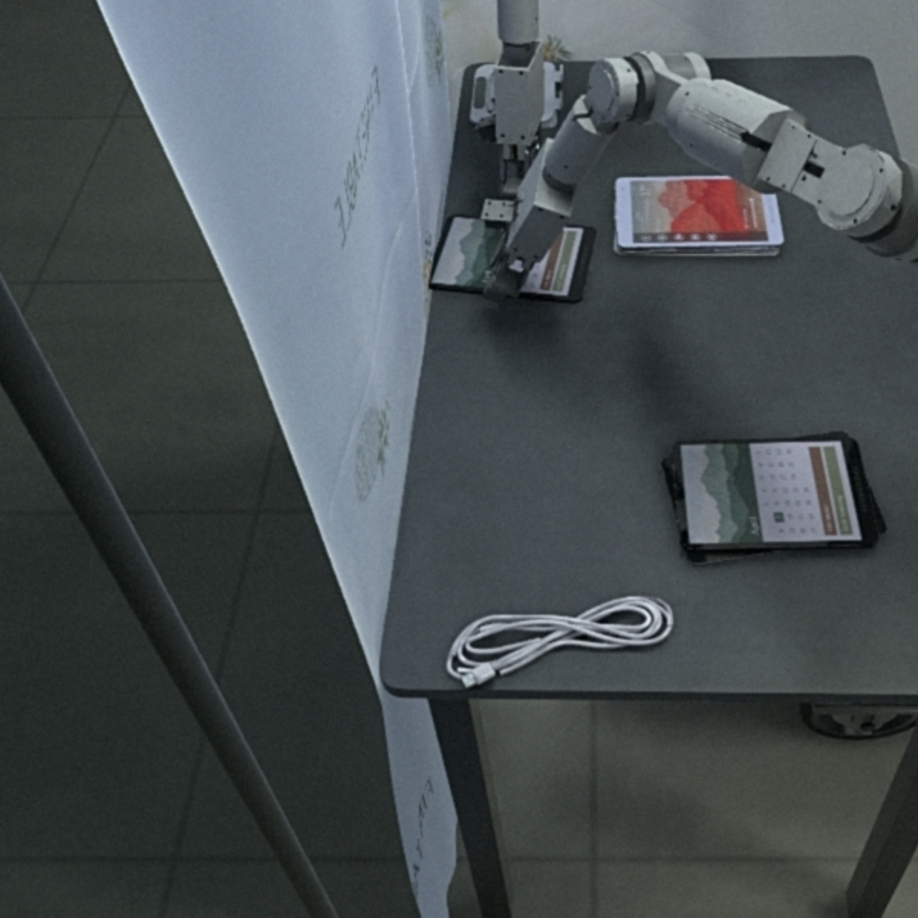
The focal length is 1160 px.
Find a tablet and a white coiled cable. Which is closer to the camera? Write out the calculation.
Tablet: at (712, 478), depth ≈ 117.3 cm
White coiled cable: at (487, 670), depth ≈ 103.2 cm
Compare the depths: 103.2 < 117.3
Closer: white coiled cable
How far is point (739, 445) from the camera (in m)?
1.20
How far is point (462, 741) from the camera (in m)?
1.18
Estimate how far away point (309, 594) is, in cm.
196.0
